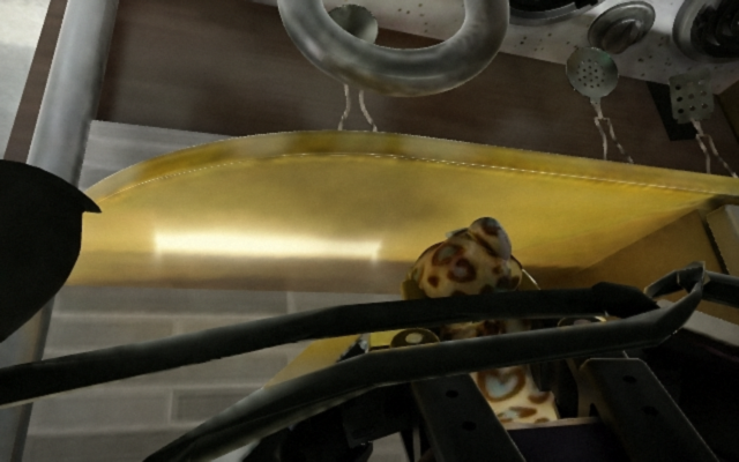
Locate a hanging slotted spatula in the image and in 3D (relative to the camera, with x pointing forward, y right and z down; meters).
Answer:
[688,77], at (0.404, 0.259, -0.124)

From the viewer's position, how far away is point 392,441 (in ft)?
0.817

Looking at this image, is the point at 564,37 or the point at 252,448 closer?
the point at 252,448

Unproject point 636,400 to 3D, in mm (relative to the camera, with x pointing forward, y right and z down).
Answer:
(86, 46, 29)

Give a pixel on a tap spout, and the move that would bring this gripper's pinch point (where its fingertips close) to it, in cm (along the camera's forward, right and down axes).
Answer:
(307, 31), offset (3.0, -5.6, -10.3)

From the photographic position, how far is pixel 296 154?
15.3 cm

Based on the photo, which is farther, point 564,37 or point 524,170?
point 564,37

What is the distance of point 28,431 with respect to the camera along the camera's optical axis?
0.678 ft

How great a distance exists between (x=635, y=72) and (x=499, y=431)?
20.15 inches

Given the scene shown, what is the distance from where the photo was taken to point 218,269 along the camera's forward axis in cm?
23.1

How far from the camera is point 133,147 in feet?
0.909

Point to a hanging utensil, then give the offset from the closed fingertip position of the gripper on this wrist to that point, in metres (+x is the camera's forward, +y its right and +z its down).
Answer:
(610,72), offset (0.214, 0.152, -0.145)

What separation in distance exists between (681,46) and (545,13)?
14.5 cm

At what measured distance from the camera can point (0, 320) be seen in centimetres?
4.8

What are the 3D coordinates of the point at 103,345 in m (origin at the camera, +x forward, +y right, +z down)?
(0.229, -0.122, 0.053)

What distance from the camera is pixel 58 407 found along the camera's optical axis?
0.700 ft

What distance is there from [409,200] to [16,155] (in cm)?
23.5

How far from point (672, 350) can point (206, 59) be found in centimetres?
33.3

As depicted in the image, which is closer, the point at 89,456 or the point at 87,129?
the point at 89,456

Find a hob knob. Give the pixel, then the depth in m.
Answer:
[617, 31], 0.426 m

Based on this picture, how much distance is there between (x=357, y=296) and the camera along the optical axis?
278 millimetres
